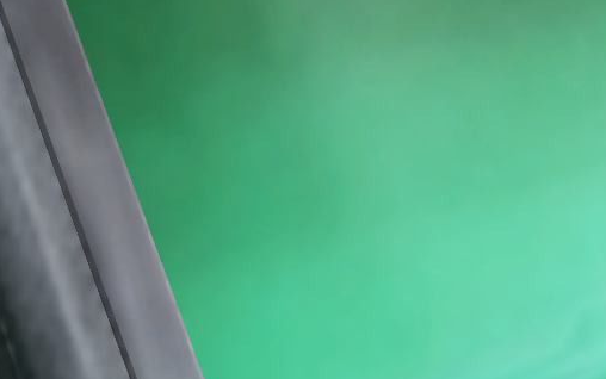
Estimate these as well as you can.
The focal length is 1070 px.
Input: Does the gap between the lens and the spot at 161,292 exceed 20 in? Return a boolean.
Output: False
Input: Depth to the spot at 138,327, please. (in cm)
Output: 19.9
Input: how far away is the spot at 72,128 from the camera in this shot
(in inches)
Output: 8.0
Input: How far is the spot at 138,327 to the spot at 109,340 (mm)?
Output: 7
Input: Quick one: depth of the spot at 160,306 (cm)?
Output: 20.1
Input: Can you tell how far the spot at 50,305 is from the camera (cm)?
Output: 22.3
